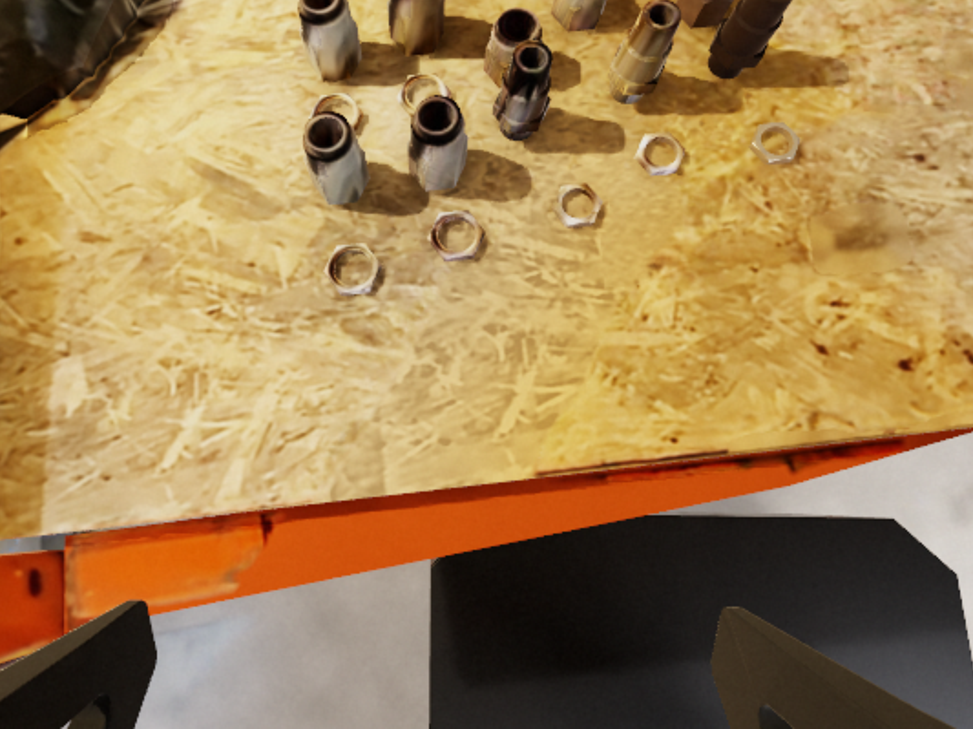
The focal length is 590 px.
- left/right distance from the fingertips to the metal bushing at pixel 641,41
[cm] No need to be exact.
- 10 centimetres to the right
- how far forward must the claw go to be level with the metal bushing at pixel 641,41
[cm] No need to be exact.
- 23 centimetres
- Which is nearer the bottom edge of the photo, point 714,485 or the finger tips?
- the finger tips
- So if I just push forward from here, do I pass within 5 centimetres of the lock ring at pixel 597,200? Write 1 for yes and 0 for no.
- 0
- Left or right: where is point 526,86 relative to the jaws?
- right
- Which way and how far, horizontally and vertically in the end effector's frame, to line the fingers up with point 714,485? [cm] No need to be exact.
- 14 centimetres to the right / 7 centimetres down
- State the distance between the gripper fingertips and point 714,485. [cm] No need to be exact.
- 23 centimetres
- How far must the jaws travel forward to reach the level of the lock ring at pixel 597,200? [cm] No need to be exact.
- 23 centimetres
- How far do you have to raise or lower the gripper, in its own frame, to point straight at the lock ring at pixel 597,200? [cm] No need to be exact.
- 6 centimetres up
